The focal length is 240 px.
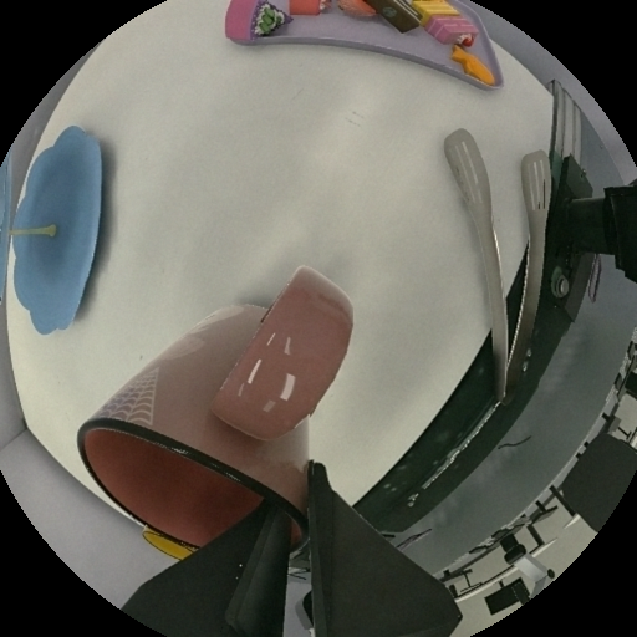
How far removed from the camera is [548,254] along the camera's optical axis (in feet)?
0.548

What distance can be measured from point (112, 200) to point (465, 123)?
362 mm

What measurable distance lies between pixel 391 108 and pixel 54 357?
0.522 metres

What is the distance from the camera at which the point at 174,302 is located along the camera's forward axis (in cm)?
19.0

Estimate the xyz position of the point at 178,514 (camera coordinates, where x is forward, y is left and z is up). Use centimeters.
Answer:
(7.7, 6.8, -9.6)

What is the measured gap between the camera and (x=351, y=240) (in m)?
0.182

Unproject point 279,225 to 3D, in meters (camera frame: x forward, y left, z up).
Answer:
(0.178, 0.031, 0.072)

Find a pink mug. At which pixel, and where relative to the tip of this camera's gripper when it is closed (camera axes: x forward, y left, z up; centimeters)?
(225, 434), offset (-3.0, 1.6, 4.0)

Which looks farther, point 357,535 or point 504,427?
point 504,427

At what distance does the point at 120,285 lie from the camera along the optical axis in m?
0.184

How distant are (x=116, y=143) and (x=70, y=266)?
14.9cm

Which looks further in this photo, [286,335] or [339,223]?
[339,223]

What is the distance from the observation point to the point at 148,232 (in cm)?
17.4

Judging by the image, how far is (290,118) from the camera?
0.155 m

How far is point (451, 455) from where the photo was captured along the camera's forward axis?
0.236 m

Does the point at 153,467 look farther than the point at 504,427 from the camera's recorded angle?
No

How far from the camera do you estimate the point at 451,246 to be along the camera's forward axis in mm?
184

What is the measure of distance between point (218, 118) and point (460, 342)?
0.307 m
